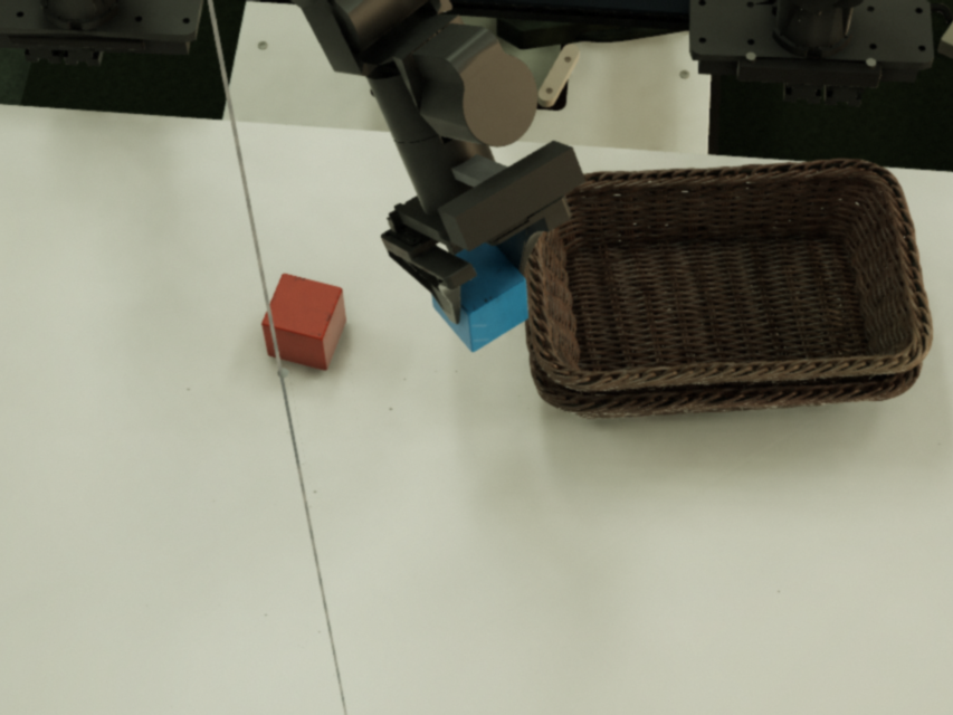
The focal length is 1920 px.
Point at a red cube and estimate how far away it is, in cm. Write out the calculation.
Position in the image: (303, 306)
Edge pixels: (294, 362), (316, 281)
Size in pixels = sqrt((316 - 294)^2 + (362 - 281)^2) = 84 px
Physical size ≈ 6.9 cm
Depth = focal length * physical size / size in pixels = 1920 * 6.9 / 84 = 157.7 cm
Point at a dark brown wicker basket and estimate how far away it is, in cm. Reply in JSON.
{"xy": [551, 336], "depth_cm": 143.3}
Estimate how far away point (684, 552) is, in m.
1.449
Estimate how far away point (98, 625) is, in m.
1.425
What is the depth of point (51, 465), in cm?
149.2
